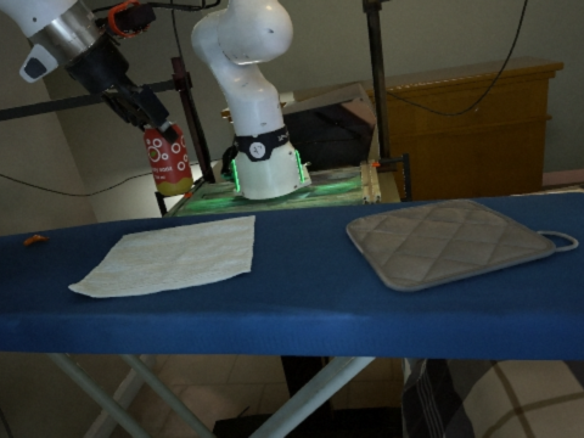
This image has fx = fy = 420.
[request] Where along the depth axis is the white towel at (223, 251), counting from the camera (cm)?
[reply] approximately 62.3 centimetres
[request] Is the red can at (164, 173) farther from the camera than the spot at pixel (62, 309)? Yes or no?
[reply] yes
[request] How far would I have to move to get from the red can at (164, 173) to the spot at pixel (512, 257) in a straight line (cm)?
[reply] approximately 53.7 centimetres
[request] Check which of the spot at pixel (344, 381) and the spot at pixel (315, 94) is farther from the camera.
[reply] the spot at pixel (315, 94)
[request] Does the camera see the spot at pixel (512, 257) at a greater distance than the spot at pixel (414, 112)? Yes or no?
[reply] no
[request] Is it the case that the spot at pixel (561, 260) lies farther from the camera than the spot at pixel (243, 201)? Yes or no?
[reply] no
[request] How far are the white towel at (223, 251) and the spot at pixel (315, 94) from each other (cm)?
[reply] approximately 201.2 centimetres
